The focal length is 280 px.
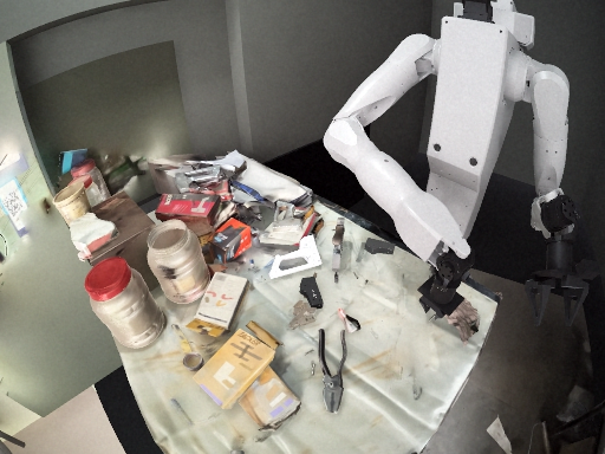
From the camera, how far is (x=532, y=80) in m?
0.474

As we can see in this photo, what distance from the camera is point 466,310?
64.8cm

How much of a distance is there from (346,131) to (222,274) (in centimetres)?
52.1

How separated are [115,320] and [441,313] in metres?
0.755

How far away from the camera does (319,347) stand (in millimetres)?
600

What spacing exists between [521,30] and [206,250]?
46.15 inches

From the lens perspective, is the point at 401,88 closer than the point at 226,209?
Yes

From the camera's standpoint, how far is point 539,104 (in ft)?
1.613

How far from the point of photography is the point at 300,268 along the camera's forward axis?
31.34 inches

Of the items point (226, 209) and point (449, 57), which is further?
point (226, 209)

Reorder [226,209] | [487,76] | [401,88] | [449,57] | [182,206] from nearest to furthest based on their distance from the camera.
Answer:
[487,76]
[449,57]
[401,88]
[182,206]
[226,209]

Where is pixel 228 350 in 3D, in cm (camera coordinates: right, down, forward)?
(-16.4, 27.4, 55.7)

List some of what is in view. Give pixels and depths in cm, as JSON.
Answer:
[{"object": "worn cardboard box", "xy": [272, 401], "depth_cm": 48.3}, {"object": "jar", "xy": [132, 305], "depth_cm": 53.2}, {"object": "yellow box", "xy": [214, 376], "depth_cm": 51.0}]

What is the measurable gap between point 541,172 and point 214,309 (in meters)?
1.034

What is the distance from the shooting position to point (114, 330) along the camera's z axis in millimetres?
534

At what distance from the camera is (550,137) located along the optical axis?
0.521 metres

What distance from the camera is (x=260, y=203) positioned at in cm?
95.6

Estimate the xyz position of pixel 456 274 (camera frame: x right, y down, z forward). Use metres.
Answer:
(0.301, 0.093, 0.476)
